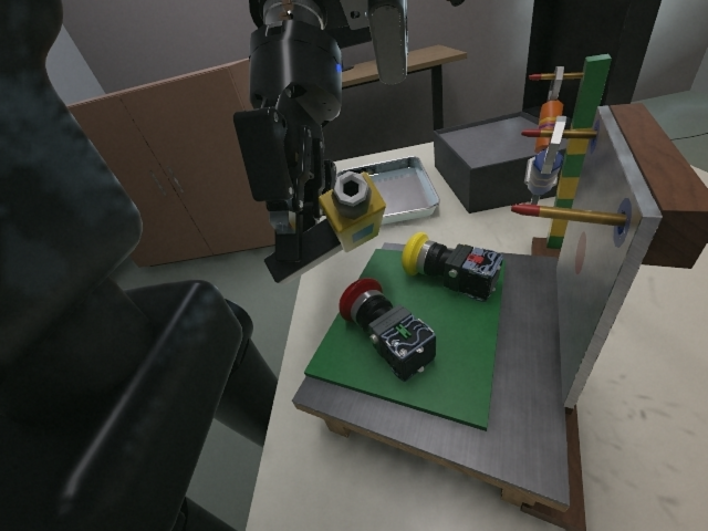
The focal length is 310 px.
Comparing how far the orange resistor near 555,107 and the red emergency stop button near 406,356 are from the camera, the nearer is the red emergency stop button.
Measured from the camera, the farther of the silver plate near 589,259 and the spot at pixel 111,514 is the spot at pixel 111,514.
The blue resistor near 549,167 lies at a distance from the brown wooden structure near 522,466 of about 16.9 cm.
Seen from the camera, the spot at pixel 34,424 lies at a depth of 25.3 cm.
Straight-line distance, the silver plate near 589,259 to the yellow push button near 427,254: 12.6 cm.
